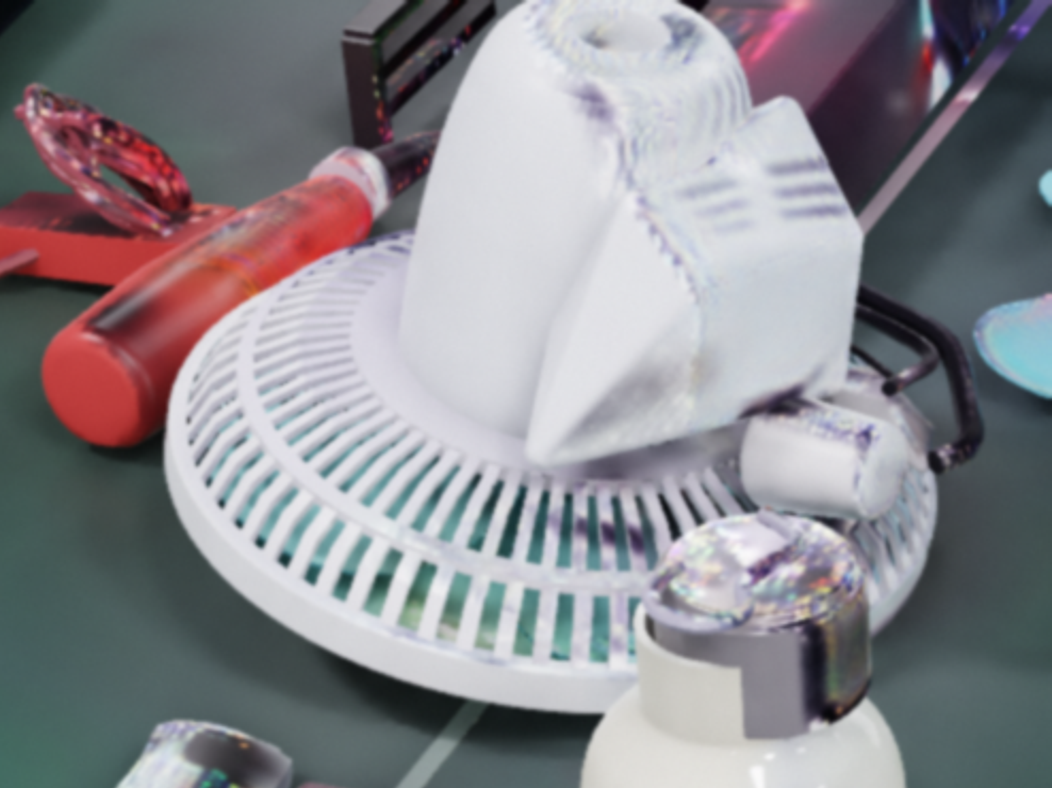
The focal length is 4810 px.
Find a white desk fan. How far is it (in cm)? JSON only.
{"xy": [680, 324], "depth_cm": 122.9}
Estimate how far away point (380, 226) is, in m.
1.54
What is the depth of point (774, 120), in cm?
125.8
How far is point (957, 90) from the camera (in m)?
1.58
